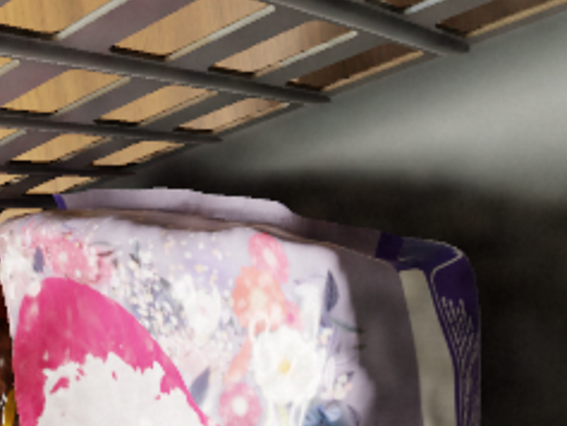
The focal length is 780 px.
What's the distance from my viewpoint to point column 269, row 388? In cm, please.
About 14.4 cm.
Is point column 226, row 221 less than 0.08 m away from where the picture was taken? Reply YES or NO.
NO.
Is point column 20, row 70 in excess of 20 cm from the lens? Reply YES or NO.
NO.
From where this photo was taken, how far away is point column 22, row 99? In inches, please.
About 13.1 in.
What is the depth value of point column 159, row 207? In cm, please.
About 19.5 cm.
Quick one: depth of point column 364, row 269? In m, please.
About 0.137 m.
